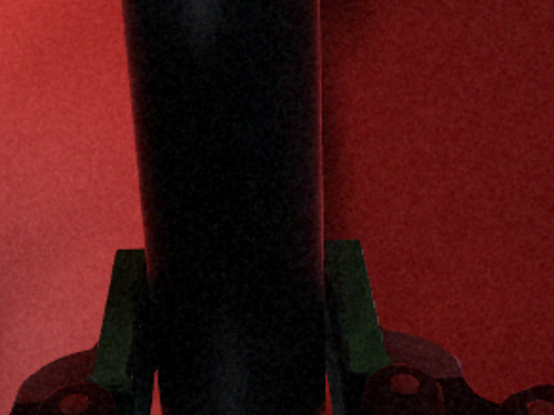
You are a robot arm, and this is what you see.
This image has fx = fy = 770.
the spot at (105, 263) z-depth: 21.4 centimeters
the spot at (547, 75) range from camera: 21.2 centimeters
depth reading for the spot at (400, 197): 21.5 centimeters
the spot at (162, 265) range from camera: 12.7 centimeters
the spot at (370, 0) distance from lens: 20.8 centimeters
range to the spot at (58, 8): 20.5 centimeters
